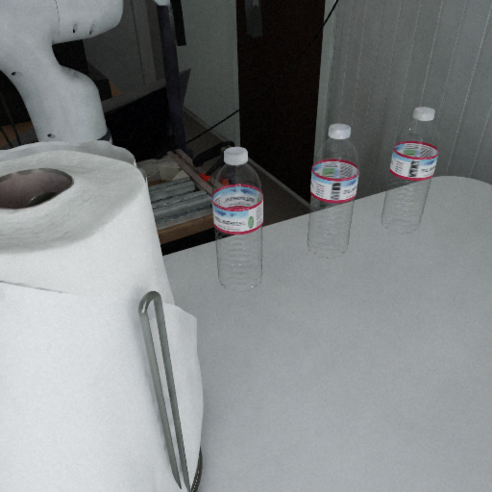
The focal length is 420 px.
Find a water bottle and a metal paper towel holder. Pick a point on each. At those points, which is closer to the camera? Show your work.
Water bottle: pixel (400, 197), depth ≈ 65.1 cm
Metal paper towel holder: pixel (158, 309), depth ≈ 22.8 cm
Depths: 22.8 < 65.1
Closer to the camera: metal paper towel holder
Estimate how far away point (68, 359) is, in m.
0.200
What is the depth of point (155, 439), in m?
0.274
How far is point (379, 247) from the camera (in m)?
0.660
